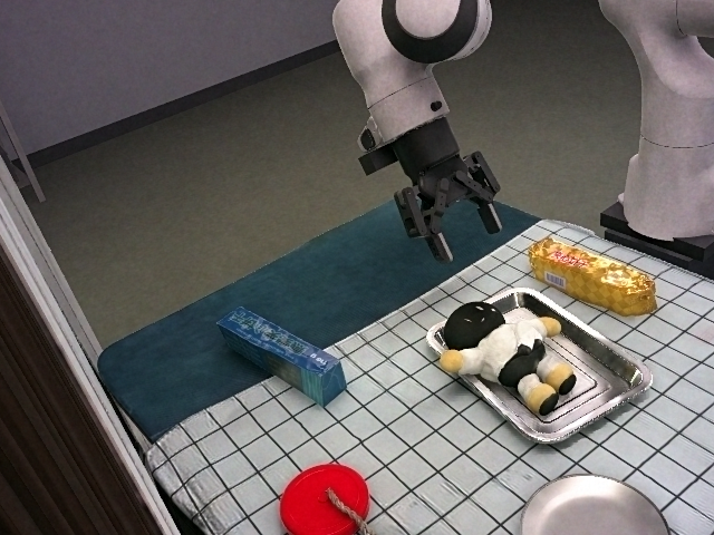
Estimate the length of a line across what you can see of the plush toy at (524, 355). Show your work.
True size ~ 16.3 cm
Edge pixels: (447, 320), (576, 380)
Size in pixels = sqrt((576 - 447)**2 + (380 - 320)**2) = 142 px
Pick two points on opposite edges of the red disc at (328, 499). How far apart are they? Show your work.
True size ~ 9.4 cm
Edge pixels: (280, 499), (370, 499)
Size in pixels = 370 - 280 = 90 px
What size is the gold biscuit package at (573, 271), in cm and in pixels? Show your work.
True size ~ 18.2 cm
Edge pixels: (528, 254), (655, 302)
Size in pixels = sqrt((655 - 528)**2 + (302 - 254)**2) = 136 px
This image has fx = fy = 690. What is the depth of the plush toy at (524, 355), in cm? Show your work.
Distance from the camera = focal length * true size / size in pixels = 690 * 16.3 / 142 = 79.2 cm
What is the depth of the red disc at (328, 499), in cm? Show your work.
Distance from the camera = focal length * true size / size in pixels = 690 * 9.4 / 90 = 72.1 cm
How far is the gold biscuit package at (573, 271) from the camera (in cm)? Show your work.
Distance from the camera = focal length * true size / size in pixels = 690 * 18.2 / 136 = 92.3 cm
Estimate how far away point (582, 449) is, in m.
0.74
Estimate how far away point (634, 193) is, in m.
1.04
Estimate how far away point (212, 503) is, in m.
0.74
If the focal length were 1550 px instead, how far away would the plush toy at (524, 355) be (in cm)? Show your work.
Distance from the camera = focal length * true size / size in pixels = 1550 * 16.3 / 142 = 177.9 cm
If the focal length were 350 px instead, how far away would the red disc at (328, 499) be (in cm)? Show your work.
Distance from the camera = focal length * true size / size in pixels = 350 * 9.4 / 90 = 36.6 cm
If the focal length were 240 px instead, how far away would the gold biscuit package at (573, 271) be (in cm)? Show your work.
Distance from the camera = focal length * true size / size in pixels = 240 * 18.2 / 136 = 32.1 cm
